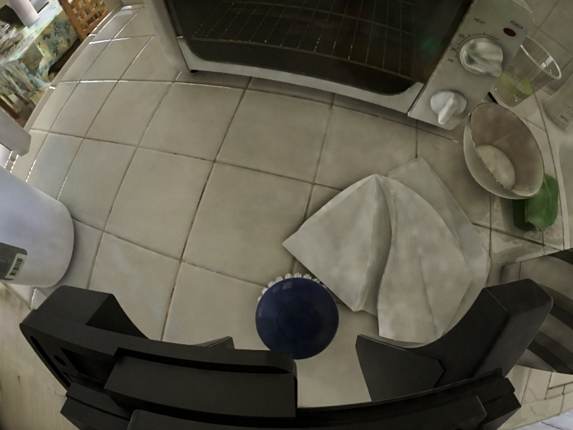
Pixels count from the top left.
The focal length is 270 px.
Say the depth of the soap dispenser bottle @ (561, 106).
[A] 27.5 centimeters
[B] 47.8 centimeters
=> A
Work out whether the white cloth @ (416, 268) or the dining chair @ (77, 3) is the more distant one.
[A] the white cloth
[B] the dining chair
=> B
